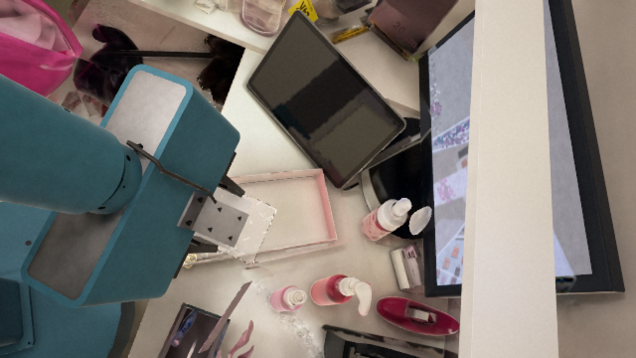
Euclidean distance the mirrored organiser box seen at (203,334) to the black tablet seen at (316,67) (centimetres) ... 43.4
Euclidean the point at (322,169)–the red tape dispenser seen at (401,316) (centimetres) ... 27.5
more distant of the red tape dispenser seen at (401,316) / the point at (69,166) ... red tape dispenser seen at (401,316)
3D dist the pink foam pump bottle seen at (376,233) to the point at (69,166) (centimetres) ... 50.9
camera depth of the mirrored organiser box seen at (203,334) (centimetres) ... 51.6
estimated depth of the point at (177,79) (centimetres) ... 23.1
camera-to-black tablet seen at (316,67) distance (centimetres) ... 62.8
